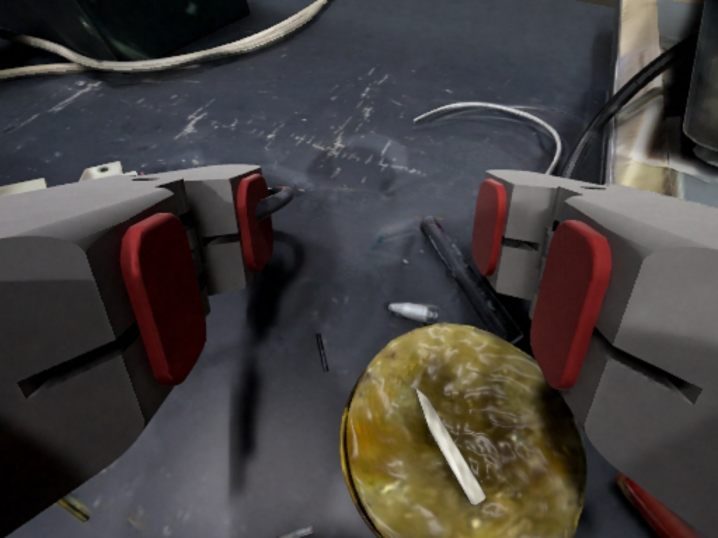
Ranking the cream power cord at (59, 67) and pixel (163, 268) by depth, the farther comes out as the cream power cord at (59, 67).
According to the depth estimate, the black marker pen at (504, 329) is 13 cm from the camera.
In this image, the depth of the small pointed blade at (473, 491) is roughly 9 cm.
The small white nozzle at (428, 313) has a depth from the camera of 14 cm.
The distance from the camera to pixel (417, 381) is 11 cm.
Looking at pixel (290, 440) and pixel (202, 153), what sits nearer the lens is pixel (290, 440).
